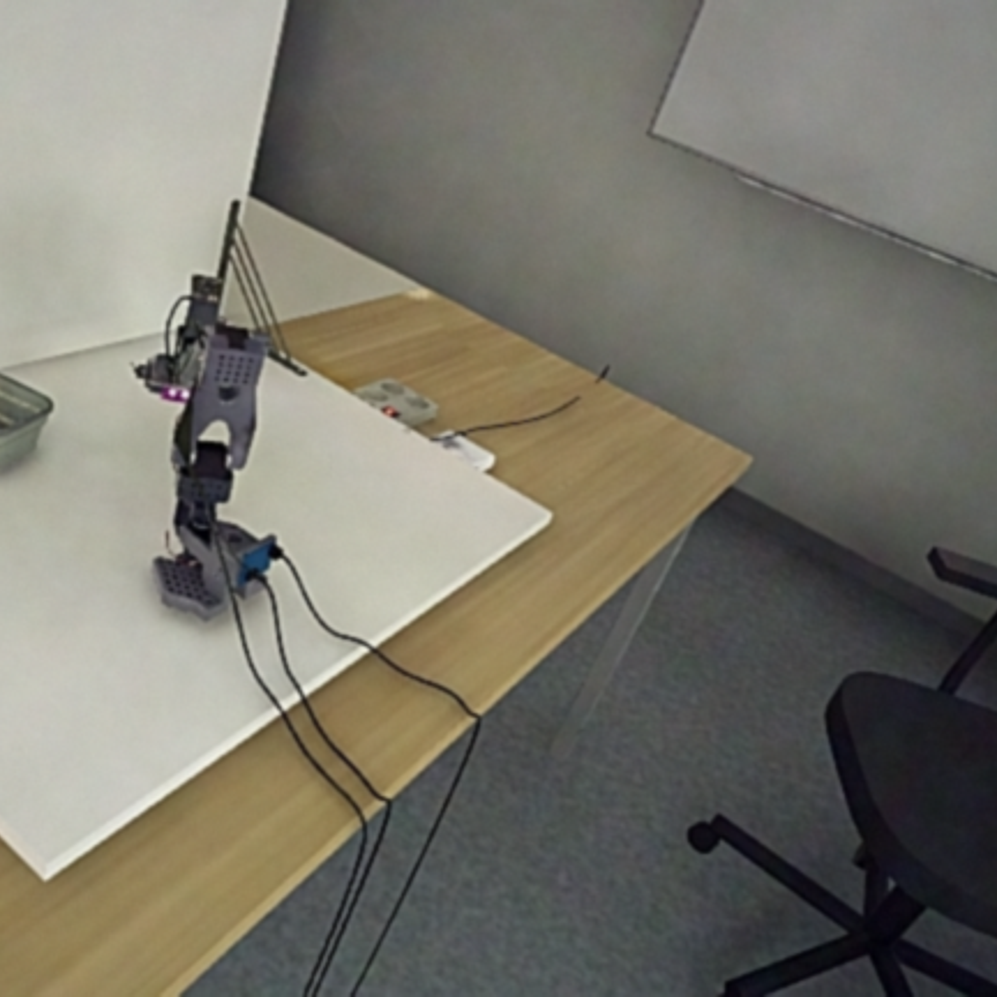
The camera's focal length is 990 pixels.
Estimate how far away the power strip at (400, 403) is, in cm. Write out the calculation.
True size ≈ 10.2 cm
Edges: (369, 385), (428, 419)
Size in the image = sqrt((428 - 369)^2 + (419 - 385)^2) = 68 px
Depth = focal length * true size / size in the image = 990 * 10.2 / 68 = 148.5 cm
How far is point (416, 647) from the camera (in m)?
1.020
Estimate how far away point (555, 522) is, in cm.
131.1
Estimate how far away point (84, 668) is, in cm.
85.1
